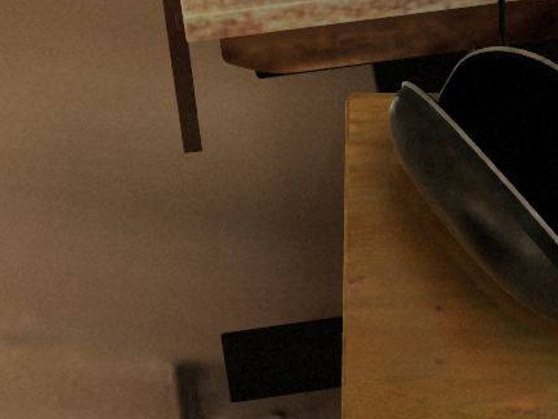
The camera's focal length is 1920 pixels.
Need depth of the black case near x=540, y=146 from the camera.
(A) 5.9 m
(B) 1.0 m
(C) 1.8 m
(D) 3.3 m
B

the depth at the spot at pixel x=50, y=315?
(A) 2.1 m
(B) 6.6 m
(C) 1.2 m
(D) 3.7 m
A

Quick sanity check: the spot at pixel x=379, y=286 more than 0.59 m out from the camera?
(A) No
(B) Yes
B

